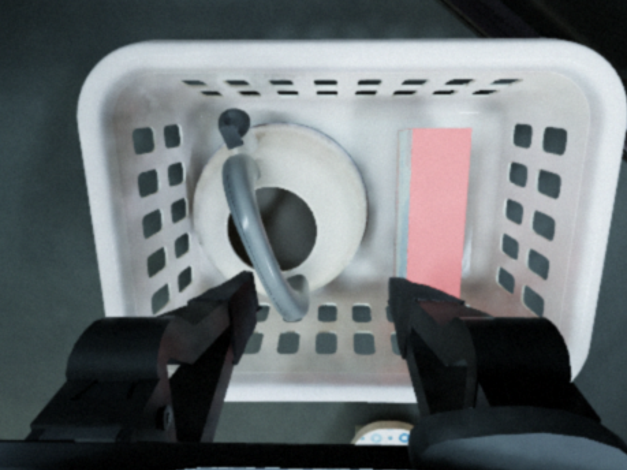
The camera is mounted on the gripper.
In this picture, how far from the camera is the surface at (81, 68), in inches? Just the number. 13.2
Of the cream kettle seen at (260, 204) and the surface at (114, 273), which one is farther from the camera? cream kettle seen at (260, 204)
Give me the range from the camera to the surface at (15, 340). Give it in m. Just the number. 0.400
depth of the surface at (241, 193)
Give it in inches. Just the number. 9.1
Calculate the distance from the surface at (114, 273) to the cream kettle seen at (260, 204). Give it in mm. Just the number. 123
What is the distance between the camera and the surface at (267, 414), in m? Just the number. 0.409
